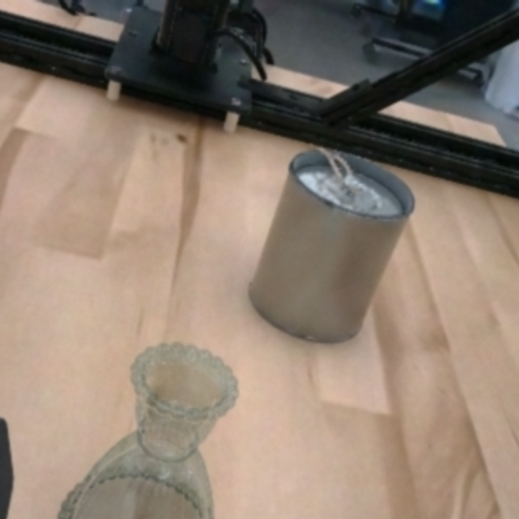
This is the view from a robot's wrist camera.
In camera coordinates, the metal can at <321, 282> has a depth of 47.2 cm.
In the left-right direction, the metal can at <321, 282> is displaced from the claw by 4.3 cm right.
The horizontal offset in the image from the tool tip to the point at <237, 308> is 0.5 cm left.
Depth-wise, along the approach, the point at <237, 308> lies in front of the fingers by 37.4 cm.
